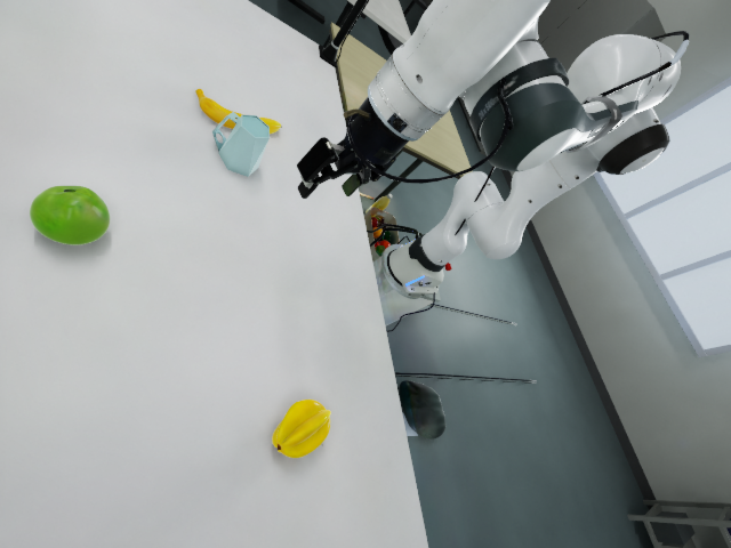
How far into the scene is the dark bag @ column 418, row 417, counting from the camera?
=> The camera is 1630 mm from the dark bag @ column 418, row 417.
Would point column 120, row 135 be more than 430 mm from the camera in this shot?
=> Yes.
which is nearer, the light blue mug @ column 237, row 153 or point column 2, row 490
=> Point column 2, row 490 is in front.
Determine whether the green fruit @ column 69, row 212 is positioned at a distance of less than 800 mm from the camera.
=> Yes.
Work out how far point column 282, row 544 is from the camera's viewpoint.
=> Its depth is about 479 mm.
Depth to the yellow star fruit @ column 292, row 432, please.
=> 505 mm from the camera.
